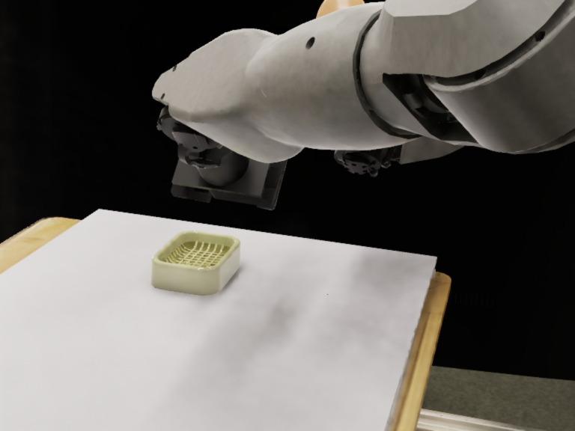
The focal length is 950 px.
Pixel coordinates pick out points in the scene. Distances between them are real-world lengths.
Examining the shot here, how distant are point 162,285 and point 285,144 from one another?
38.4cm

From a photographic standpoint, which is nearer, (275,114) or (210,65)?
(275,114)

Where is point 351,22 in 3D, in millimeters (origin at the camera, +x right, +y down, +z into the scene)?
(44, -133, 650)

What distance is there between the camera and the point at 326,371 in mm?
950

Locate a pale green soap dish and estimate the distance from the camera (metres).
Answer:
[193,256], 1.181 metres

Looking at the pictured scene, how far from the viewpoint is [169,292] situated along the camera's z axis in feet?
3.650

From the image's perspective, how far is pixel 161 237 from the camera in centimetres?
128.4

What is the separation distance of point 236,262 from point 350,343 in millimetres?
227

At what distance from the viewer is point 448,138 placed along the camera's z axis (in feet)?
2.038

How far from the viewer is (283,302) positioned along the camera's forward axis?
110.3cm

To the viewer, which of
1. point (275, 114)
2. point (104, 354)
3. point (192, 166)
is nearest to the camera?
point (275, 114)

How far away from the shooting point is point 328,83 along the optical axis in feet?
2.141

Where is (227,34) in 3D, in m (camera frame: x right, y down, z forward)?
(-0.052, -0.158, 0.822)

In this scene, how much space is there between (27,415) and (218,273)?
0.329 meters

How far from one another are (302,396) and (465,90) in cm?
45.2

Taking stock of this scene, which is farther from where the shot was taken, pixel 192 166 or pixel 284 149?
pixel 192 166

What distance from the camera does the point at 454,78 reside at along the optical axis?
21.35 inches

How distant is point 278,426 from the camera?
0.847m
